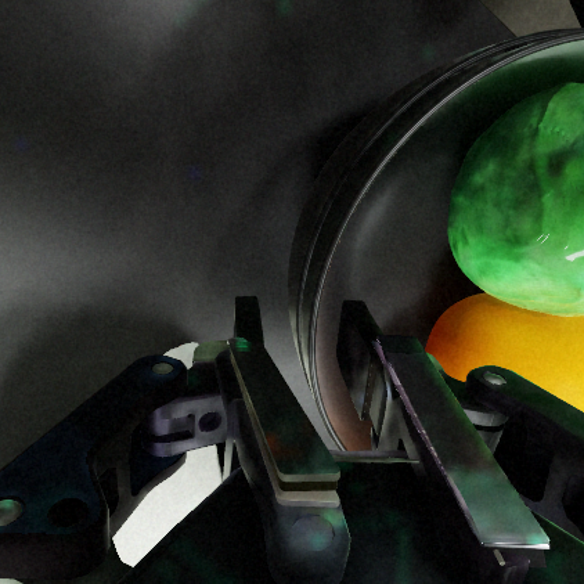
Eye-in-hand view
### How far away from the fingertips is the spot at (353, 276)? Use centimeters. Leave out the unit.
6.1

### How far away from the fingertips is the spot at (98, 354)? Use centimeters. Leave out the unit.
10.3

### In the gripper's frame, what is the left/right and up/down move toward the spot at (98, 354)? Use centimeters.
left by 8.1, down by 3.9

